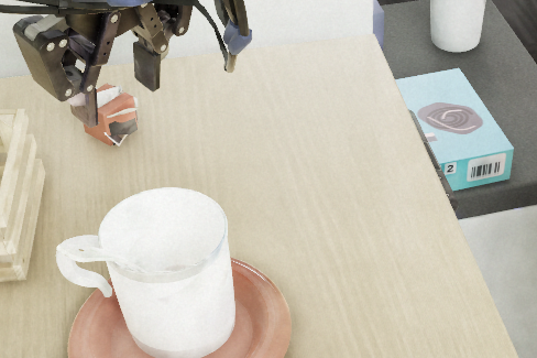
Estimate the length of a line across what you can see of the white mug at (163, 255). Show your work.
True size ≈ 10.5 cm
Edge pixels: (123, 200), (226, 340)
Size in pixels = sqrt((226 - 123)^2 + (340 - 200)^2) = 174 px
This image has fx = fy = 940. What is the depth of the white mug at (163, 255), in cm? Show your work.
Distance = focal length * true size / size in pixels = 940 * 10.5 / 174 = 56.7 cm
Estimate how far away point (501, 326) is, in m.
0.611
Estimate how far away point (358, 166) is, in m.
0.718
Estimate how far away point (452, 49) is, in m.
1.192
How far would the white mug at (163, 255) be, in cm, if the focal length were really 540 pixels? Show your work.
Distance = focal length * true size / size in pixels = 540 * 10.5 / 174 = 32.6 cm
